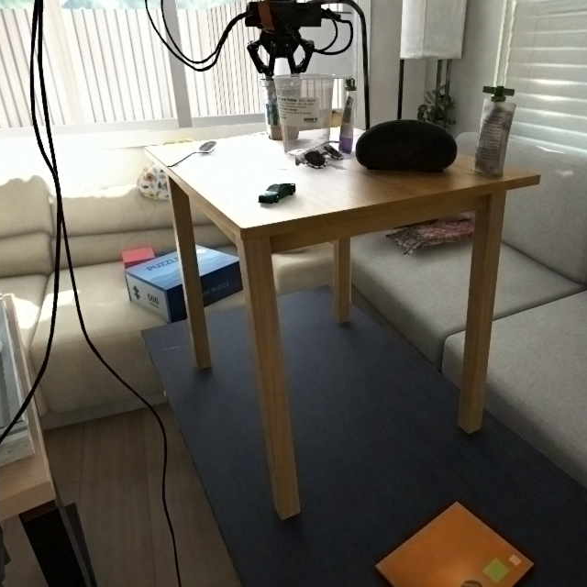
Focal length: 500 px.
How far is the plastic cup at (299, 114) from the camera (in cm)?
90.6
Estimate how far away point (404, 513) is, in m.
0.864
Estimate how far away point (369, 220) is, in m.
0.729
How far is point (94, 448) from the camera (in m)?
1.569
